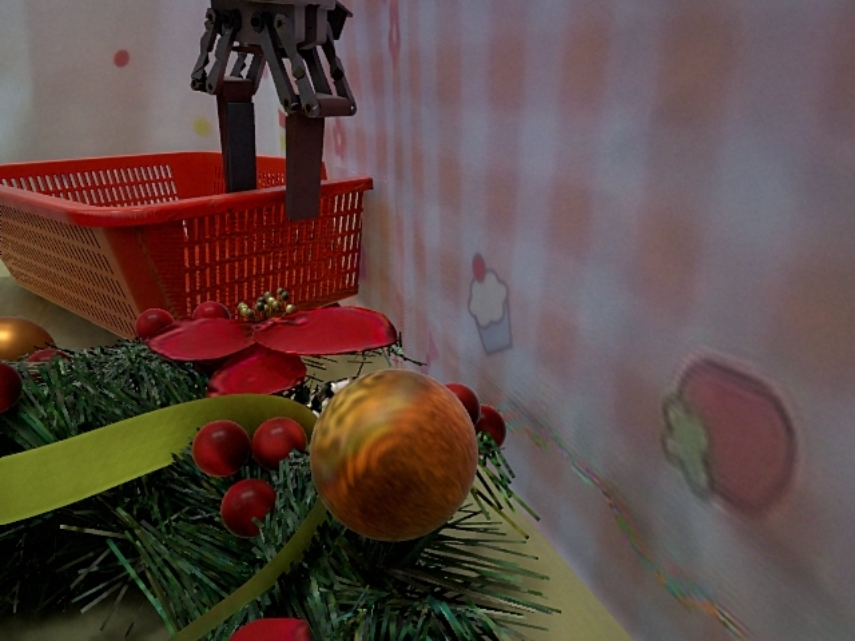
Any idea how wide the gold ball ornament @ column 392, row 468 is? In millimetres, please.
=> I'd estimate 36 millimeters.
Please tell me the depth of the gold ball ornament @ column 392, row 468 as seen from the camera. In millimetres, please.
=> The depth is 115 millimeters.
